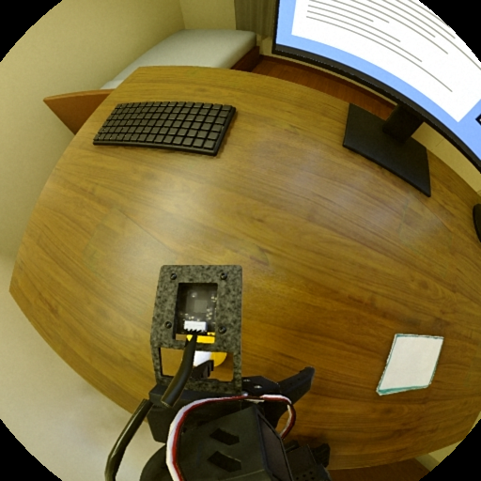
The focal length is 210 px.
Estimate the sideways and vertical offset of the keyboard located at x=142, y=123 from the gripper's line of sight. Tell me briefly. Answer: 17.5 cm left and 35.1 cm up, roughly.
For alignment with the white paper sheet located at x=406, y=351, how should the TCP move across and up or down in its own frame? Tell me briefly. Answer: Approximately 28.5 cm right and 6.2 cm down.
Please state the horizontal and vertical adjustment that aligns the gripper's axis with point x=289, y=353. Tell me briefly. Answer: Shift 7.7 cm right and 2.9 cm down.
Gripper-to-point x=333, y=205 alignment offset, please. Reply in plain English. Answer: 15.4 cm right and 18.0 cm up to line up with point x=333, y=205.
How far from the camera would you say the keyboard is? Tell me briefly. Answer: It's roughly 31.8 cm from the lens.
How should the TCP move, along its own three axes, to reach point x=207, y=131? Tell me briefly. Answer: Move 4.4 cm left, 31.1 cm up and 10.1 cm forward.
